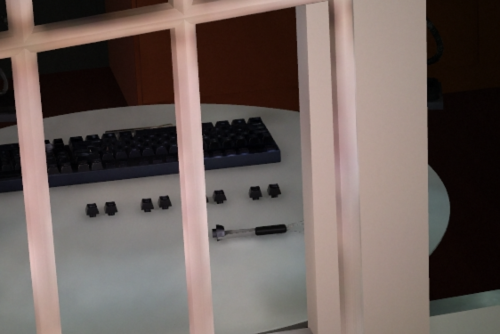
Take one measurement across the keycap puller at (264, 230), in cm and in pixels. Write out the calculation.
Real span ≈ 8.0 cm
Edges: (226, 234), (286, 228)
Span in pixels = √((286 − 226)² + (234 − 228)²) = 60 px
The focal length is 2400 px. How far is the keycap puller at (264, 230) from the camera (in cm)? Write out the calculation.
Distance = focal length × real span ÷ span in pixels = 2400 × 8.0 ÷ 60 = 320.0 cm
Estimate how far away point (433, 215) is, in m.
3.188
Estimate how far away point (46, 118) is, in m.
3.602
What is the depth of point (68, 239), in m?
3.187
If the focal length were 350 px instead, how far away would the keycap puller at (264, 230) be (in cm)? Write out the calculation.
Distance = focal length × real span ÷ span in pixels = 350 × 8.0 ÷ 60 = 46.7 cm
